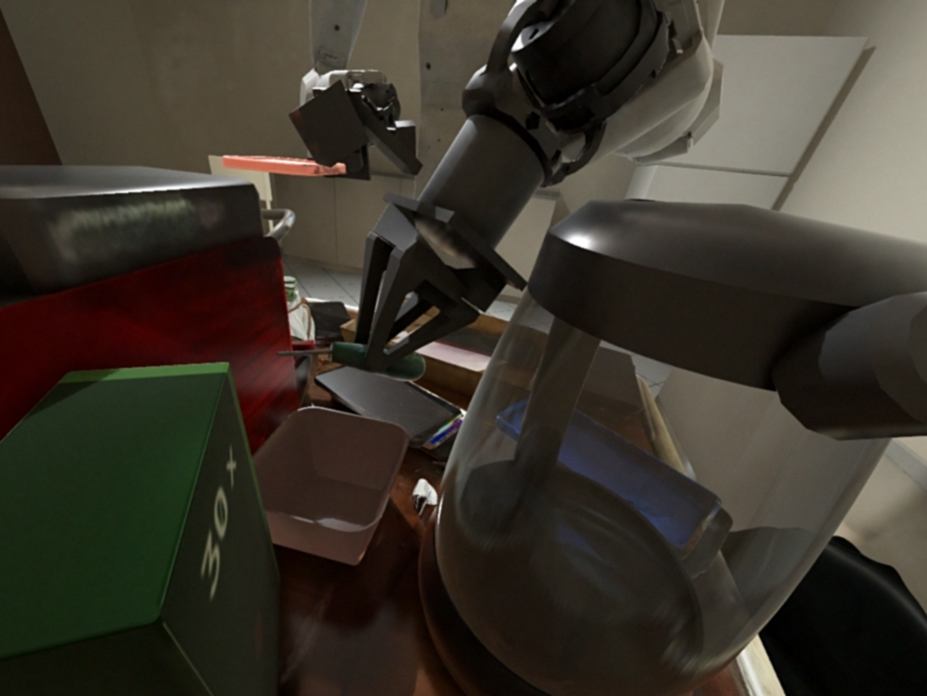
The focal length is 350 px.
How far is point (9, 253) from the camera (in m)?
0.122
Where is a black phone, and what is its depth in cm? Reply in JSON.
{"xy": [445, 424], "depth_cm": 33.3}
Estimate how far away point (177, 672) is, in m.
0.076
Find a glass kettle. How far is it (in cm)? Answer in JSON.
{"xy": [765, 383], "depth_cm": 7.9}
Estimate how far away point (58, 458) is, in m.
0.094
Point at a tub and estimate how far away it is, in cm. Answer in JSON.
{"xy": [328, 451], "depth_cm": 29.5}
